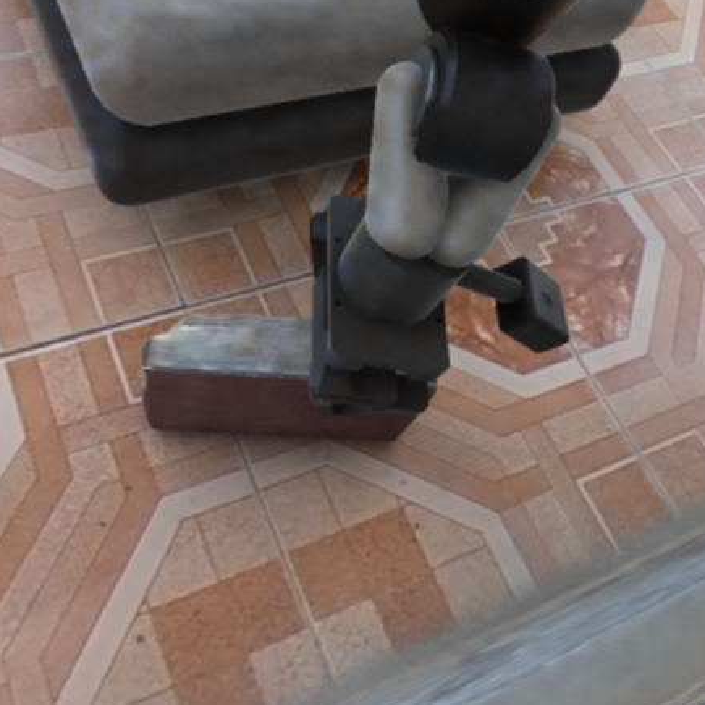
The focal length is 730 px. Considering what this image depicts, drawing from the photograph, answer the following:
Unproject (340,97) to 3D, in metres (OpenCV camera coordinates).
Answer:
(-0.010, -0.198, 0.568)

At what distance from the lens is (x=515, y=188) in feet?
1.095

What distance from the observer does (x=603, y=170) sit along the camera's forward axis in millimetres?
752

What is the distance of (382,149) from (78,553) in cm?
32.6

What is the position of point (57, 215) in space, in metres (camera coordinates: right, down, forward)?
(-0.240, -0.111, 0.580)

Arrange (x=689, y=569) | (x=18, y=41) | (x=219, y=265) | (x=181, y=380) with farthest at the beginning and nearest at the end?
(x=18, y=41) > (x=219, y=265) > (x=181, y=380) > (x=689, y=569)

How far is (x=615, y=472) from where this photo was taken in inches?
23.16

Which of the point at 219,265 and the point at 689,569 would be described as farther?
the point at 219,265

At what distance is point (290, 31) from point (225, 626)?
0.393 m

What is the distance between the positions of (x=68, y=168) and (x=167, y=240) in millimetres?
108

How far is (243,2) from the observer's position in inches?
18.51

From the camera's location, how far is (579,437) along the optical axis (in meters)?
0.596

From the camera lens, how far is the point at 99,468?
0.494 meters

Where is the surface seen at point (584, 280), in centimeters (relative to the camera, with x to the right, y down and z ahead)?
(21.0, -6.5, 67.7)

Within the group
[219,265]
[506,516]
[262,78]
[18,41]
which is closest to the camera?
[262,78]

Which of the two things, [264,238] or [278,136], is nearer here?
[278,136]

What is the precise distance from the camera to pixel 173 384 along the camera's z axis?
0.450 m

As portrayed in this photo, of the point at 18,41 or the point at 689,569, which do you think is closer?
the point at 689,569

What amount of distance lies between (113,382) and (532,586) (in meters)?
0.335

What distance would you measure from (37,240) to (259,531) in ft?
0.950

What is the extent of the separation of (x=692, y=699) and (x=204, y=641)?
0.296m

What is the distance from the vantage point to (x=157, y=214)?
604 millimetres

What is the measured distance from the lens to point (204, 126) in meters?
0.525
